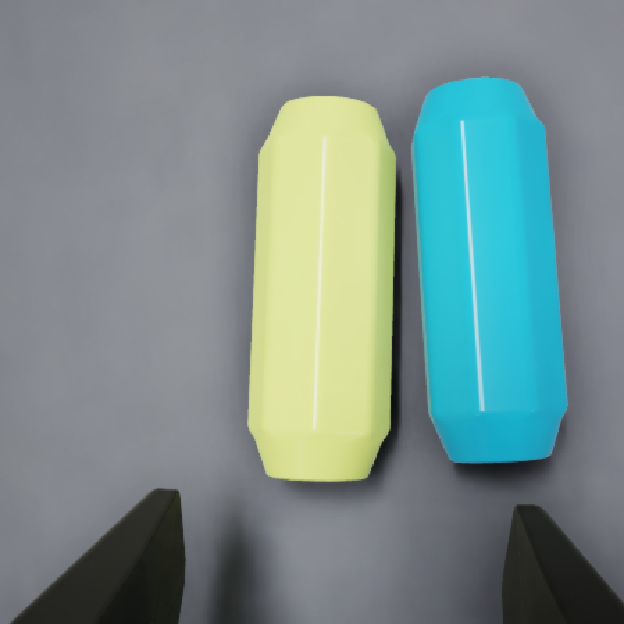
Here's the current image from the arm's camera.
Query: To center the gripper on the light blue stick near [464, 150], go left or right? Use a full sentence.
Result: Compared with the jaws, the light blue stick near [464, 150] is off to the right.
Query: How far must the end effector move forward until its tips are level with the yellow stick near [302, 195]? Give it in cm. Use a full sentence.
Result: Along the tool axis, the yellow stick near [302, 195] sits beyond the tool tip by 3.1 centimetres.
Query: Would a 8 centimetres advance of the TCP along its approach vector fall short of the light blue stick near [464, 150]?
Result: nope
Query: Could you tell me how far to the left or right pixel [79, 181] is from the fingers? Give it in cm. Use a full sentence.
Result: The left-right offset of pixel [79, 181] with respect to the end effector is 4.2 centimetres to the left.
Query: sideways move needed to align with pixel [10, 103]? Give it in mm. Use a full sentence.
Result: With respect to the gripper tips, the lateral displacement of pixel [10, 103] is 53 millimetres to the left.
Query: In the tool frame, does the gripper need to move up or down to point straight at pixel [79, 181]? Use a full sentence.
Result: In the gripper's own frame, pointing straight at pixel [79, 181] requires the gripper to move up.
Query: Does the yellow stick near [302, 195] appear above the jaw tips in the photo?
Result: Yep.
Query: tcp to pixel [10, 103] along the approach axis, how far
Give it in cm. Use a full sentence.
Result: In the pointing direction, the distance still to close between the jaws and pixel [10, 103] is 5.5 centimetres.
